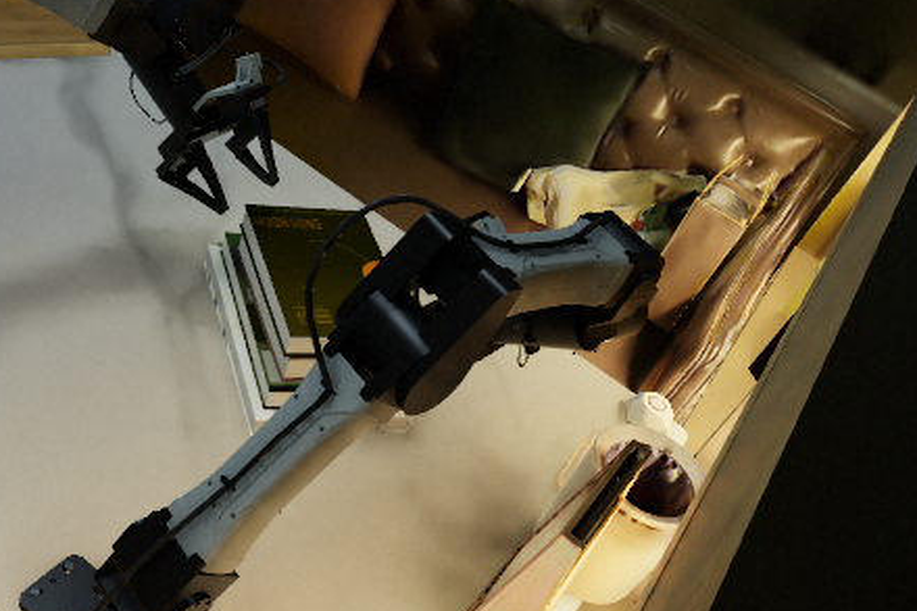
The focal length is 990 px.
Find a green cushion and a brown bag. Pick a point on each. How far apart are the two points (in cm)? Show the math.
Green cushion: pixel (519, 113), depth ≈ 209.3 cm
Brown bag: pixel (680, 274), depth ≈ 193.6 cm
Difference in the image plane ≈ 46.4 cm
Depth difference = 209.3 - 193.6 = 15.7 cm
Total distance = √(difference in the image plane² + depth difference²) = √(46.4² + 15.7²) = 49.0 cm
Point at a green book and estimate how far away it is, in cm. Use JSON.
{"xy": [251, 326], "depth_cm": 111.2}
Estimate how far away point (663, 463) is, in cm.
105.8
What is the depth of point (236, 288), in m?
1.170
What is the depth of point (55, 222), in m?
1.215
